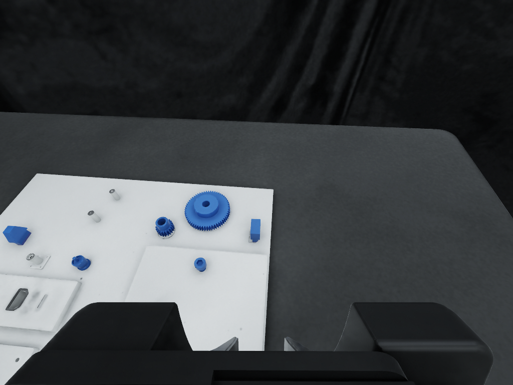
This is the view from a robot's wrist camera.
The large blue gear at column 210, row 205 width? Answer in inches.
2.4 in
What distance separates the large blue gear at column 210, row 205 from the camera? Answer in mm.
323 mm
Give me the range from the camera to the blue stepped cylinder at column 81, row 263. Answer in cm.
28.0 cm
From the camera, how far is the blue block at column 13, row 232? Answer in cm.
29.7 cm
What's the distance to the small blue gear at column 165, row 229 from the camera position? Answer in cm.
31.0 cm
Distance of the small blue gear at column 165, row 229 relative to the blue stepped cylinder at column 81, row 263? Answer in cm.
9.8 cm
